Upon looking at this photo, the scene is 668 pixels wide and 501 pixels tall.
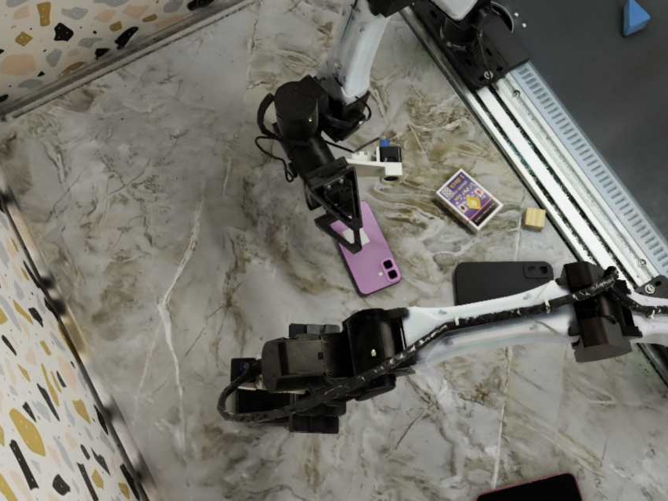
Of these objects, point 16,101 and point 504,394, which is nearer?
point 504,394

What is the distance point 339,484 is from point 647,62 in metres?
0.872

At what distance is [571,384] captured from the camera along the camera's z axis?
1.158 meters

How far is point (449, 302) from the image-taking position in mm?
1200

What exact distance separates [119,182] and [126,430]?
39.7 centimetres

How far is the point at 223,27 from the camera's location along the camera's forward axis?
4.476 ft

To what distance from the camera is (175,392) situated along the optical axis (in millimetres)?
1162

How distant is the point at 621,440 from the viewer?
113.1 centimetres

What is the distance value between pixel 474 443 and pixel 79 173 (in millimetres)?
753

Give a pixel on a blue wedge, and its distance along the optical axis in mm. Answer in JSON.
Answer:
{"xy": [635, 12], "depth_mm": 1326}

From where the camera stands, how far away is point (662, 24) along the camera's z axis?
1.360 metres

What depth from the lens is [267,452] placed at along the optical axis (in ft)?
3.711

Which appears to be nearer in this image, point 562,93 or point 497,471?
point 497,471

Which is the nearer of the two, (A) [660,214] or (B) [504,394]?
(B) [504,394]

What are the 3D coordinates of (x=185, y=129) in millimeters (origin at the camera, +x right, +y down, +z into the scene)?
(-246, -200, 1301)

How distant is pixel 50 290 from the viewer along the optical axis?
1.219 metres

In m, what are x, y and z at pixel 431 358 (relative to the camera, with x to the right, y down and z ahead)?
(0.104, 0.115, 0.827)

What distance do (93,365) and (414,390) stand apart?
0.482m
